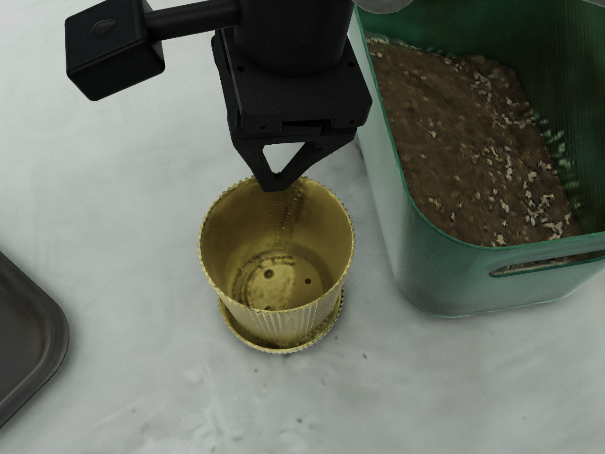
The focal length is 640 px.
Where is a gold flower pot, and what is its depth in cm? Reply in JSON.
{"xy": [279, 257], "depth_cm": 48.5}
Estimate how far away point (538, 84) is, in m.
0.52
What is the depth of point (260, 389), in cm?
45.1
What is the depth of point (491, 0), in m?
0.52
